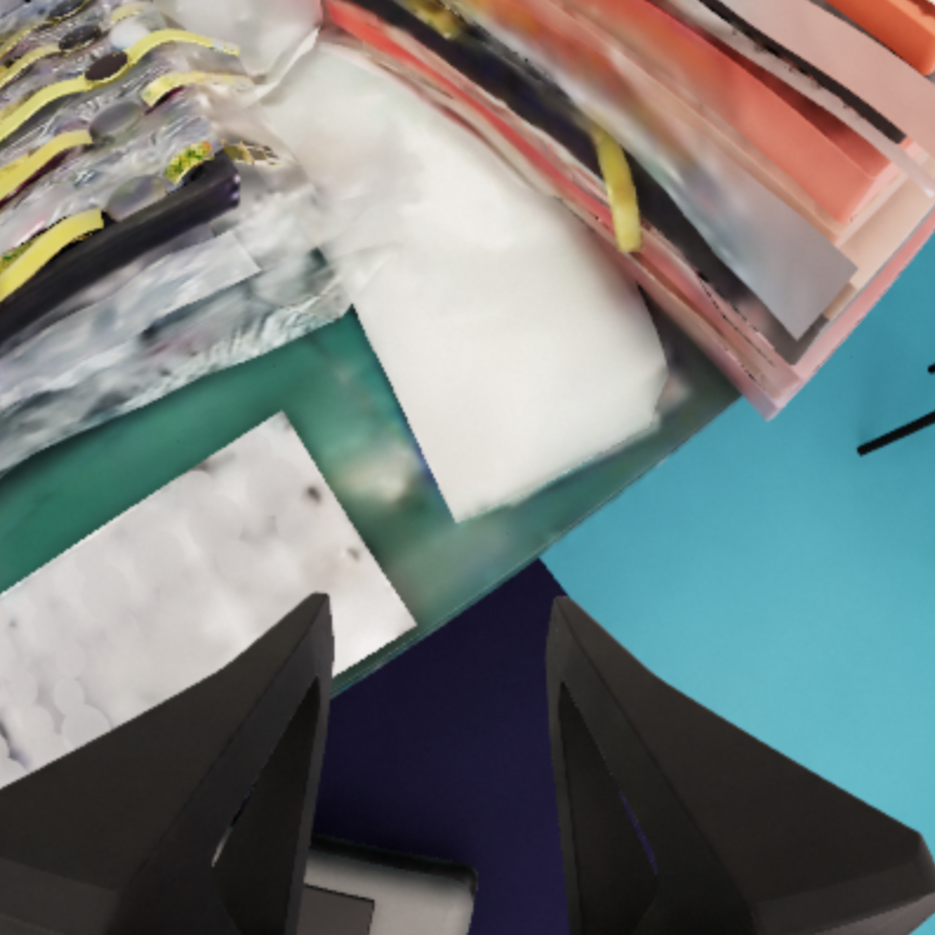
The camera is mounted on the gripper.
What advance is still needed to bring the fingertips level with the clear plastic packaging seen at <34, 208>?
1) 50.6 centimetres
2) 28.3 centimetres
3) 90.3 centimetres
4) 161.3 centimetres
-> 2
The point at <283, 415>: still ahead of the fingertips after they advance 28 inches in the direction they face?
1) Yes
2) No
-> 2
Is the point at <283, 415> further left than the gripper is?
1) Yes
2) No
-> 1
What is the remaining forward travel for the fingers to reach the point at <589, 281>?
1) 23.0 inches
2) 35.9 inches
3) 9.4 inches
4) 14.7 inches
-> 4
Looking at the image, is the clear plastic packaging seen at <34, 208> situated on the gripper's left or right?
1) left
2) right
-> 1
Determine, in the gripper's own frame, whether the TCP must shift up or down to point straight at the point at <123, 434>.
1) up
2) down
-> 2
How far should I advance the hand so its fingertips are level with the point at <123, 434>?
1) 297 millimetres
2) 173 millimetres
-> 1
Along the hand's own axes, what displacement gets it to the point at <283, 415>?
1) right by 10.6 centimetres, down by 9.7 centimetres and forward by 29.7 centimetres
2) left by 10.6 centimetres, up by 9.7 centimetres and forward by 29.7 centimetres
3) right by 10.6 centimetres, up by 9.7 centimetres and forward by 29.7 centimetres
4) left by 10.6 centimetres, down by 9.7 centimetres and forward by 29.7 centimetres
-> 4
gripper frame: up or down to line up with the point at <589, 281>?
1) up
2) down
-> 2
